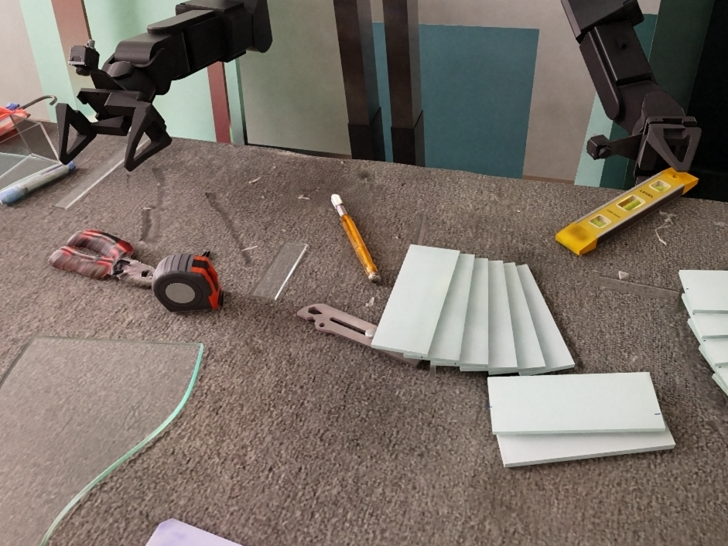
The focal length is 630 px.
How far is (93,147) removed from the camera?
1045 millimetres

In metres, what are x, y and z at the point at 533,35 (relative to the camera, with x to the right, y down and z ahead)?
(0.426, -0.595, 1.562)

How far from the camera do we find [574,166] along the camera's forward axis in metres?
2.039

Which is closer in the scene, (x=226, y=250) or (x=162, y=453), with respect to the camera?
(x=162, y=453)

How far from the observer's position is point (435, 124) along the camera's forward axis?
1.762 metres

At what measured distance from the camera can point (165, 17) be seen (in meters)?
1.828

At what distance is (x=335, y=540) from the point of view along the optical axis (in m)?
0.528

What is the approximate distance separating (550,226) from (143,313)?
1.673 feet

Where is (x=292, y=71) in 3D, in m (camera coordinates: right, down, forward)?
(-0.244, -0.688, 2.158)

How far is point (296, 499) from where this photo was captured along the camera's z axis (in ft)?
1.832

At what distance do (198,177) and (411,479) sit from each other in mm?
587

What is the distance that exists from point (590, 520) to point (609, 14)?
796 mm

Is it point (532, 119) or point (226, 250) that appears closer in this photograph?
point (226, 250)

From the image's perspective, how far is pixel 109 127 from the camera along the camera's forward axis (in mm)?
902

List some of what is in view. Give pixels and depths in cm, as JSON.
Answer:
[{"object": "curved clear glass plate", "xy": [59, 421], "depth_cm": 64.1}, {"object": "yellow spirit level", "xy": [606, 220], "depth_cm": 76.6}]

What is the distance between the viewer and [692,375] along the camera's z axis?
0.608 meters

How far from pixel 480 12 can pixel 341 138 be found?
0.685m

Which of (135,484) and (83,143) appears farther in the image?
(83,143)
